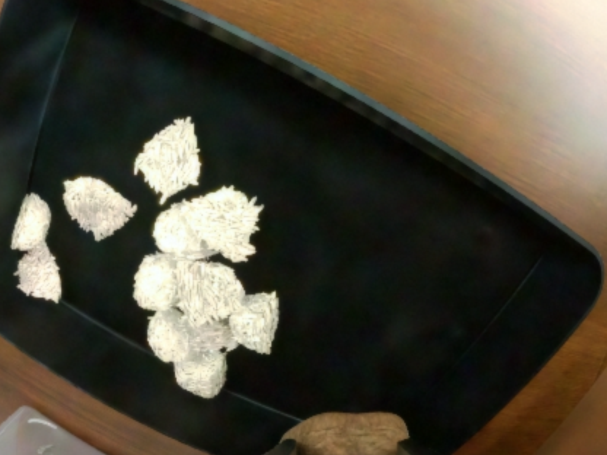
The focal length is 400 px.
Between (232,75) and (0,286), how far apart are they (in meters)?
0.18

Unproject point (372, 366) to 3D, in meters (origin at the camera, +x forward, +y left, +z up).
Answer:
(0.203, -0.036, -0.075)

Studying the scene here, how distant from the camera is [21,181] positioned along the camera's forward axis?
17.1 centimetres

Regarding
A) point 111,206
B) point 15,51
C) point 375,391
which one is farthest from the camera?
point 375,391

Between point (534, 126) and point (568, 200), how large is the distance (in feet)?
0.14

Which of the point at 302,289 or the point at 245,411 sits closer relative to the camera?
the point at 302,289

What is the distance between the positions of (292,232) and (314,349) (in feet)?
0.22

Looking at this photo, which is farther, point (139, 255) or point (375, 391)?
point (375, 391)

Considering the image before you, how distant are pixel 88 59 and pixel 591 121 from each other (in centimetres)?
23.5

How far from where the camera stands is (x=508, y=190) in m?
0.12

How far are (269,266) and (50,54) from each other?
0.467 feet

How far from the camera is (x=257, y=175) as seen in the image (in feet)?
0.55

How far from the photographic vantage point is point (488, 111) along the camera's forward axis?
0.499ft

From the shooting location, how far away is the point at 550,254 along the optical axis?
0.17 m

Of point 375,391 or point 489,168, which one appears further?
point 375,391

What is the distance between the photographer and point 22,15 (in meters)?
0.12

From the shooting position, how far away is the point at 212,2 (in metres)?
0.14

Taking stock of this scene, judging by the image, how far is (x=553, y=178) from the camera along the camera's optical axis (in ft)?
0.53

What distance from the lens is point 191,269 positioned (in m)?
0.17

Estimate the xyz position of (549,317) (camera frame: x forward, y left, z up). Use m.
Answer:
(0.155, -0.111, -0.043)

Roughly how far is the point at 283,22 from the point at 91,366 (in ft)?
0.63

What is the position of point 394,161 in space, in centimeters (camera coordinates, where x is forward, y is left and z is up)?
(16.1, -3.8, 2.7)

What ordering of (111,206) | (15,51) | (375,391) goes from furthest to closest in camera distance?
(375,391) > (111,206) > (15,51)
